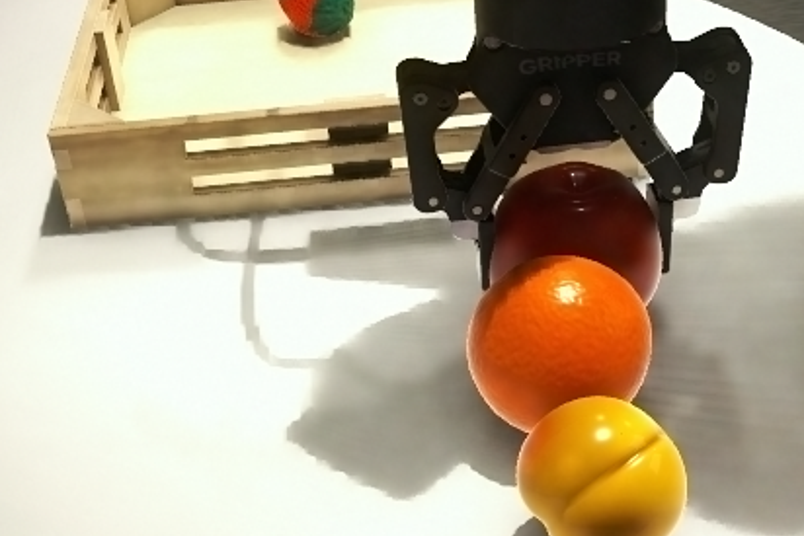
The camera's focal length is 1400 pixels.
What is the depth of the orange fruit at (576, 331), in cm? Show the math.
Physical size ≈ 7.1 cm
Opposite edges: (468, 364), (646, 311)
Size in pixels = √((646 - 468)² + (364 - 311)²) = 186 px
Distance = focal length · physical size / size in pixels = 1400 · 7.1 / 186 = 53.4 cm
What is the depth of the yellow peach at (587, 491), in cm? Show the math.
Physical size ≈ 5.2 cm
Opposite edges: (544, 524), (665, 434)
Size in pixels = √((665 - 544)² + (524 - 434)²) = 151 px
Distance = focal length · physical size / size in pixels = 1400 · 5.2 / 151 = 48.2 cm
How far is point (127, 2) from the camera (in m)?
0.895
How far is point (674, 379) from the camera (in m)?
0.587
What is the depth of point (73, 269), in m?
0.687
